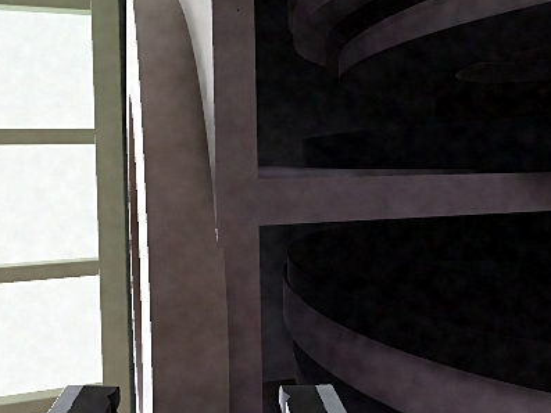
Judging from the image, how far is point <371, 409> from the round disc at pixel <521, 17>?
26.5 cm
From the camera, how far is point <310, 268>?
Somewhere near 34.7 cm.
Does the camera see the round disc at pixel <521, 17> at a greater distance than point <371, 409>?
no
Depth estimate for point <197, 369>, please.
About 14.7 cm from the camera.
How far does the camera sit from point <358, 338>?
28.8 cm.
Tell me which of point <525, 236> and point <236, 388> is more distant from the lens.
Point <525, 236>, by depth.
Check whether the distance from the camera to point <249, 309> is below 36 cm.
yes
